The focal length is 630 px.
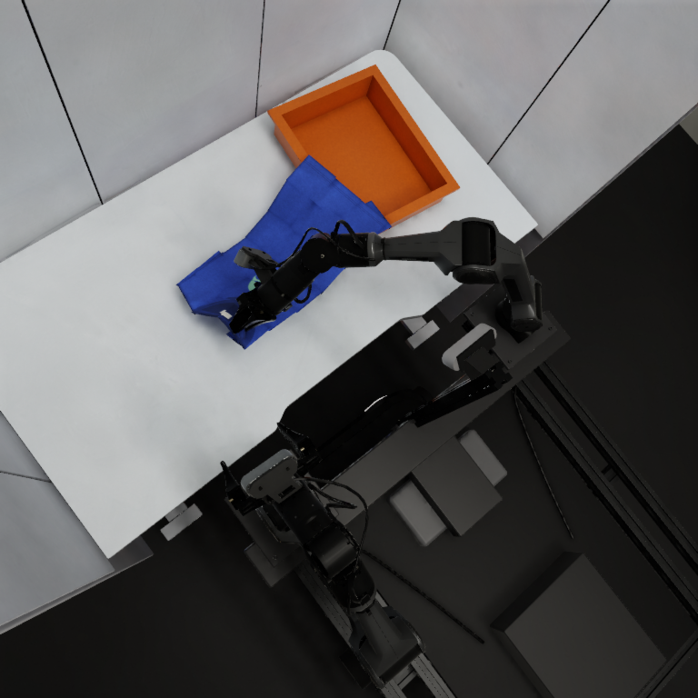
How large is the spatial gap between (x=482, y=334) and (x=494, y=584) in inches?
24.88

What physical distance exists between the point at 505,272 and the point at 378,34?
798 mm

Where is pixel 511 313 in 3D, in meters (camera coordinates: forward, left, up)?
(1.257, -0.326, 0.072)

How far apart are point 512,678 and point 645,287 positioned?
1659 mm

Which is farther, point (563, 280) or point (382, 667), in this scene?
point (563, 280)

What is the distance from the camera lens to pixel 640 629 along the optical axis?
123.1cm

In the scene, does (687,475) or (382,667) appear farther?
(687,475)

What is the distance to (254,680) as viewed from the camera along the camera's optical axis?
178.5 cm

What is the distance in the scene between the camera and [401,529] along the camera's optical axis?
1.263 m

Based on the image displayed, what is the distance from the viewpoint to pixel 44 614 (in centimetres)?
173.0

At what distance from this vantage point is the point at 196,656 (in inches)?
69.82

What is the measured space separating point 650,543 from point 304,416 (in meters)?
1.052

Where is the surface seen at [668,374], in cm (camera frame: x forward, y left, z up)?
(230.0, -117.4, -9.5)

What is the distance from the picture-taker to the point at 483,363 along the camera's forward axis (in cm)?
87.7

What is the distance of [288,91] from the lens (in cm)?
144.1

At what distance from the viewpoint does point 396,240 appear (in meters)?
1.022

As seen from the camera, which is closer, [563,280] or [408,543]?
[408,543]
